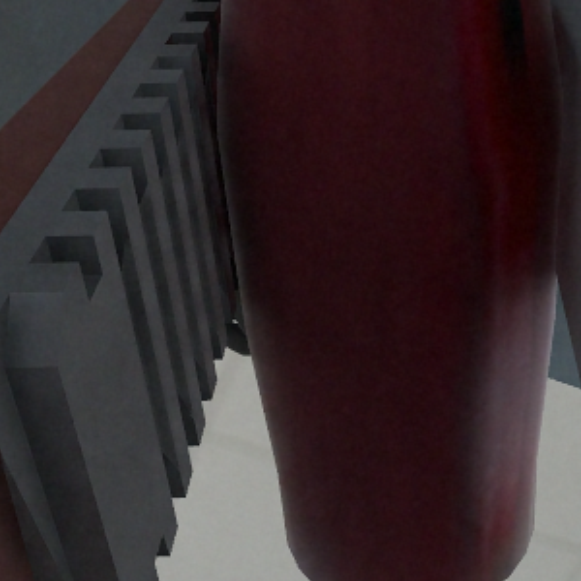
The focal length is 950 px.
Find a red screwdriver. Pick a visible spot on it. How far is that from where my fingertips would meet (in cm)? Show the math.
Where the fingertips would meet: pixel (394, 103), depth ≈ 7.4 cm
Red screwdriver: pixel (417, 283), depth ≈ 6.0 cm
Forward = object depth - fingertip depth = 6.0 - 7.4 = -1.4 cm
Right of the fingertips ≈ 0.2 cm
Down from the fingertips ≈ 1.3 cm
Total distance = √(forward² + right² + down²) = √((-1.4)² + 0.2² + 1.3²) = 1.9 cm
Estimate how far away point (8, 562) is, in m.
0.038
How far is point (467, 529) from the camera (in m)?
0.074
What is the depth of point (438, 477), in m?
0.069
